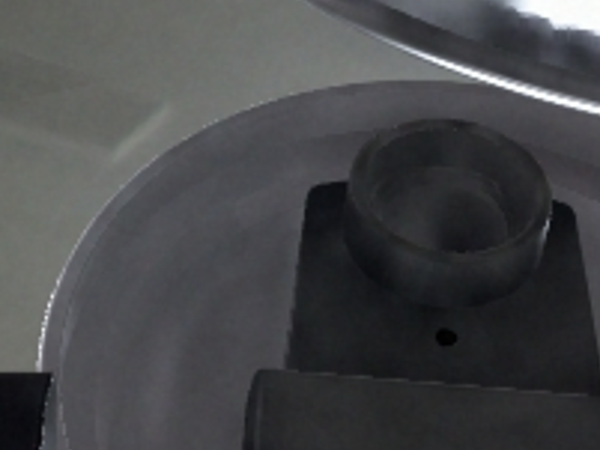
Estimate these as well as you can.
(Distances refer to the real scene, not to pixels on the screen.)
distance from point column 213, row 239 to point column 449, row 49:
8 centimetres.
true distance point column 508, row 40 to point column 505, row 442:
6 centimetres.
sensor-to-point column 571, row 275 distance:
19 centimetres.
